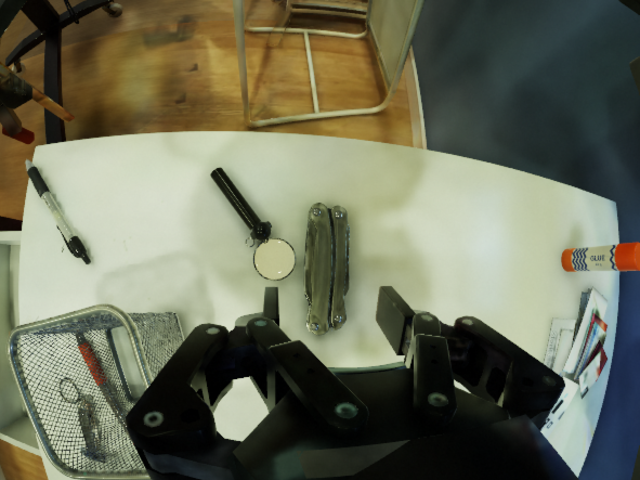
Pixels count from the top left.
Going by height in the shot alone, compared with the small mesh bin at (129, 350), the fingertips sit higher.
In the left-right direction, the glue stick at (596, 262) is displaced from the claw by 290 millimeters right.
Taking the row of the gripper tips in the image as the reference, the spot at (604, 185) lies above it.
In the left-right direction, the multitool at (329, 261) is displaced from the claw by 12 millimeters right.
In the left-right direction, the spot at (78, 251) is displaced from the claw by 199 millimeters left.
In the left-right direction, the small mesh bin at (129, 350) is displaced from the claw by 155 millimeters left.
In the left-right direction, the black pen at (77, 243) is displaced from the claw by 201 millimeters left.
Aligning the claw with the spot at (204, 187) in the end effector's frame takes 86 millimeters left and 56 millimeters up.
